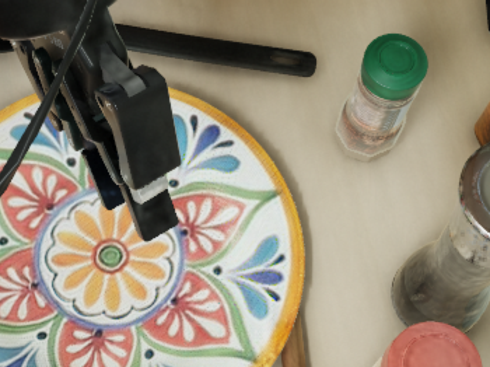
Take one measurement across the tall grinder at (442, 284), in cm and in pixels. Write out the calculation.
Physical span ≈ 6.1 cm
Opposite edges: (407, 257), (481, 316)
Apparent span = √((481 − 407)² + (316 − 257)²) = 95 px
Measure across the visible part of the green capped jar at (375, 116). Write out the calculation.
Physical span ≈ 4.5 cm
Opposite edges: (343, 103), (402, 128)
Apparent span = √((402 − 343)² + (128 − 103)²) = 64 px
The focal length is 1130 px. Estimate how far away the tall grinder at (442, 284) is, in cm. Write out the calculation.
Distance from the camera = focal length × physical span ÷ apparent span = 1130 × 6.1 ÷ 95 = 72.6 cm
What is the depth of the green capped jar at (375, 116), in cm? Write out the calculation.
Distance from the camera = focal length × physical span ÷ apparent span = 1130 × 4.5 ÷ 64 = 79.5 cm
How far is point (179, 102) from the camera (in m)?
0.818
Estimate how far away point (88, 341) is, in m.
0.763
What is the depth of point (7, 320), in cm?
76.5
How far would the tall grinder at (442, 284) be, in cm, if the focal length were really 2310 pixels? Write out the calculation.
Distance from the camera = focal length × physical span ÷ apparent span = 2310 × 6.1 ÷ 95 = 148.3 cm
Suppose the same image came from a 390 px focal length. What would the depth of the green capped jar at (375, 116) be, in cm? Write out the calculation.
Distance from the camera = focal length × physical span ÷ apparent span = 390 × 4.5 ÷ 64 = 27.4 cm
